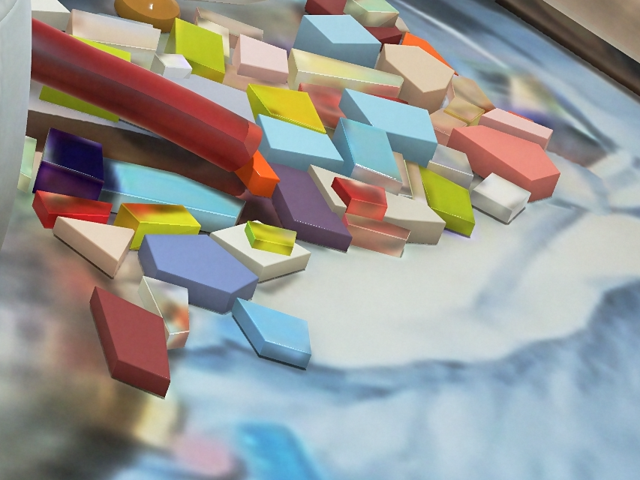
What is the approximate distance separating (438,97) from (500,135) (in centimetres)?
1.9

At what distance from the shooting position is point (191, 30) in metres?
0.534

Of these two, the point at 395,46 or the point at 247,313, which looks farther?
the point at 395,46

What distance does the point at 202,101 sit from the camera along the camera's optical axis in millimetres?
494

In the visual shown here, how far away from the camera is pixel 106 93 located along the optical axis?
0.481 meters

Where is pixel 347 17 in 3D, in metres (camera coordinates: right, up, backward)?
(0.007, 0.053, -0.565)

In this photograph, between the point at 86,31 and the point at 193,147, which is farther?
the point at 86,31

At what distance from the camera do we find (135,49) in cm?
52.6

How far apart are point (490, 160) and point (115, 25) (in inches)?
3.54

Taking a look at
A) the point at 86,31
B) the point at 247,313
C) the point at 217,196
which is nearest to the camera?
the point at 247,313

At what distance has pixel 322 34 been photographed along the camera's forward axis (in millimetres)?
554

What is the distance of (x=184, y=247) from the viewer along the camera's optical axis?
465mm

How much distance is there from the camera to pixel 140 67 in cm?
49.1

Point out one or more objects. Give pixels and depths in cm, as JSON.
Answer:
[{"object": "red handled tile nippers", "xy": [202, 129], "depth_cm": 49.0}]

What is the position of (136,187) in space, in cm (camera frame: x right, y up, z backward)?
(-3.7, 1.1, -47.8)

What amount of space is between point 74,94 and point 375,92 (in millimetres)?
93

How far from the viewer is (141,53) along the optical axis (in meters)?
0.527

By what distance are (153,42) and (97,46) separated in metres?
0.020
